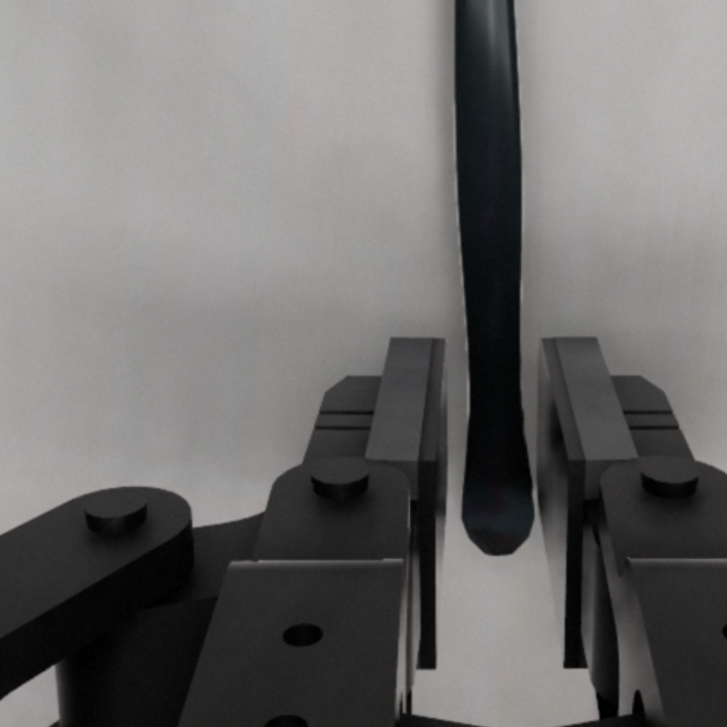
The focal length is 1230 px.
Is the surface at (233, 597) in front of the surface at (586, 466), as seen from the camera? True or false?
True
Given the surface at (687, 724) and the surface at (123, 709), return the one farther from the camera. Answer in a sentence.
Between the surface at (687, 724) and the surface at (123, 709), the object deeper in the scene is the surface at (123, 709).
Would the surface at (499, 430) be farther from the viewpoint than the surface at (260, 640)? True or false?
True
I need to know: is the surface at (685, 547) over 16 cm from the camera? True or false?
False
